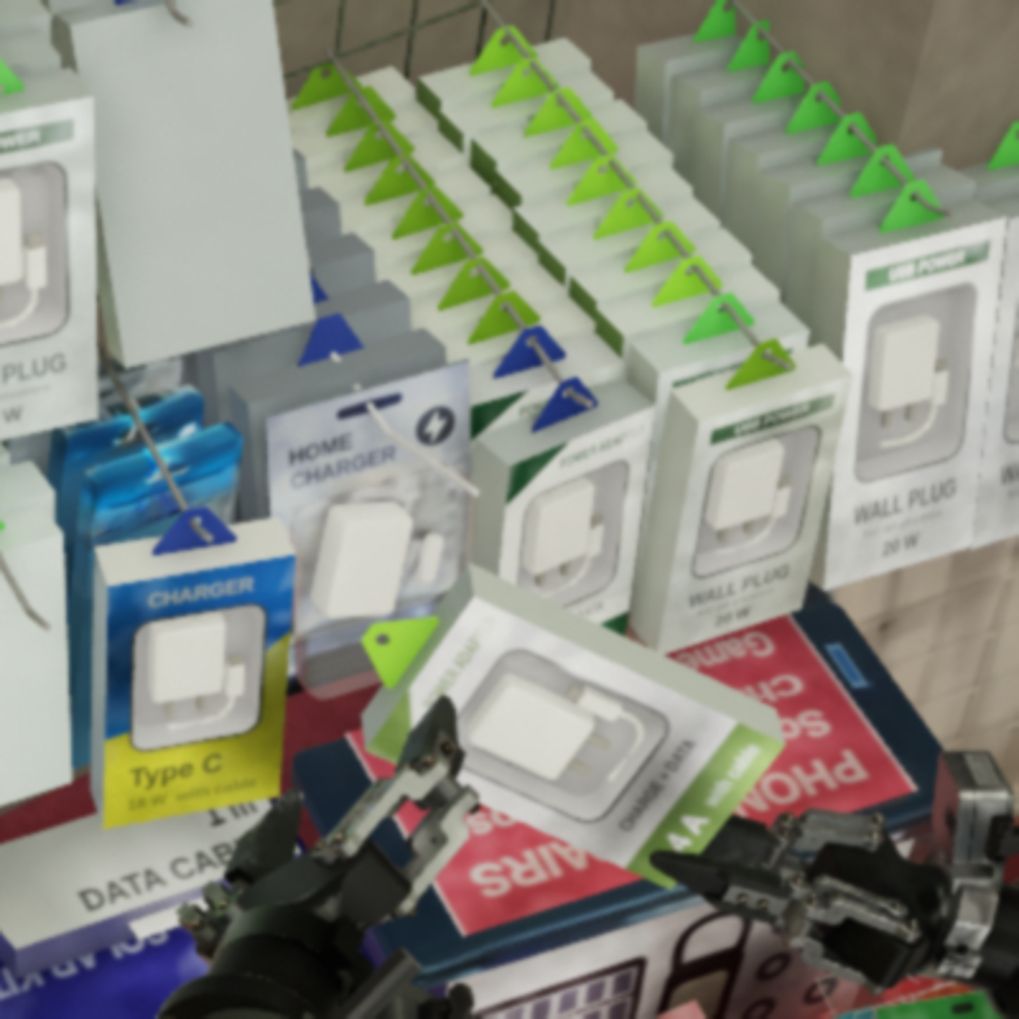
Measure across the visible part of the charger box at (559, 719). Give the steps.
Real size ≈ 9.6 cm
Opposite edges: (513, 817), (604, 626)
Apparent size = √((604 - 513)² + (817 - 626)²) = 212 px
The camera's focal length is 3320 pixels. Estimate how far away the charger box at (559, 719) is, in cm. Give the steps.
Distance from the camera = focal length × real size / apparent size = 3320 × 9.6 / 212 = 150.3 cm
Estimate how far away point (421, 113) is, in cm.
179.6
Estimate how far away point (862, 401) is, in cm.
174.7
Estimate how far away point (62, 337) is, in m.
1.43
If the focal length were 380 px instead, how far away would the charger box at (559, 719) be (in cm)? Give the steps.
Distance from the camera = focal length × real size / apparent size = 380 × 9.6 / 212 = 17.2 cm
